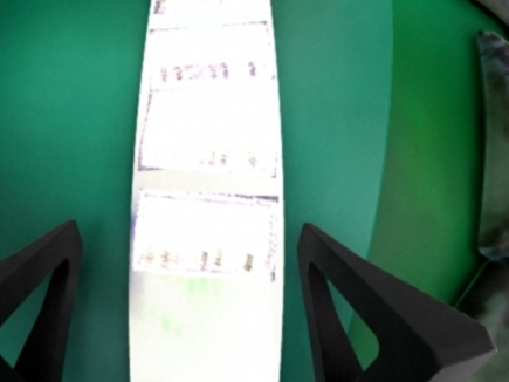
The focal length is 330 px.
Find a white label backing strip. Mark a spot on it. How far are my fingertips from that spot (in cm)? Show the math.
Where the fingertips would meet: pixel (189, 235), depth ~ 11.9 cm
White label backing strip: pixel (243, 345), depth ~ 12.3 cm
Ahead = object depth - fingertip depth = 12.3 - 11.9 = 0.4 cm
Right of the fingertips ~ 2.1 cm
Down from the fingertips ~ 4.6 cm
Total distance = sqrt(ahead**2 + right**2 + down**2) = sqrt(0.4**2 + 2.1**2 + 4.6**2) = 5.1 cm
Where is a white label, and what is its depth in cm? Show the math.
Location: (176, 241)
Edge pixels: (135, 231), (275, 239)
Apparent size = sqrt((275 - 135)**2 + (239 - 231)**2) = 140 px
Actual size ~ 5.6 cm
Depth = focal length * actual size / apparent size = 330 * 5.6 / 140 = 13.2 cm
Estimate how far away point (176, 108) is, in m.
0.136
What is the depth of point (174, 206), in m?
0.129
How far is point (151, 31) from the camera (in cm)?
14.1
